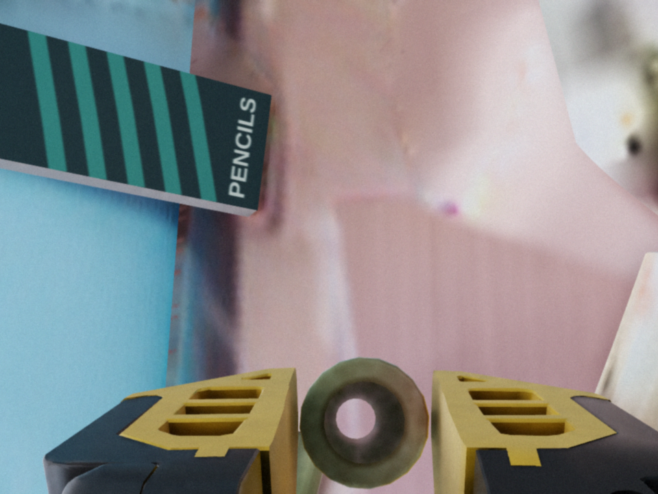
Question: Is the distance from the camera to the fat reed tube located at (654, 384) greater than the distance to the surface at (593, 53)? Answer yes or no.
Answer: No

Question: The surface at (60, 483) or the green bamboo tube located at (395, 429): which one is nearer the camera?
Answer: The surface at (60, 483).

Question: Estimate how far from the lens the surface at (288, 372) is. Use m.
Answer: I'd estimate 0.161 meters.

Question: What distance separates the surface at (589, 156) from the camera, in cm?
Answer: That's 33.3 centimeters.

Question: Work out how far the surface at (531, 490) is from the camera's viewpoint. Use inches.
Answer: Its depth is about 3.9 inches.

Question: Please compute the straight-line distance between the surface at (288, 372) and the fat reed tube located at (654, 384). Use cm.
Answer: That's roughly 15.0 centimeters.

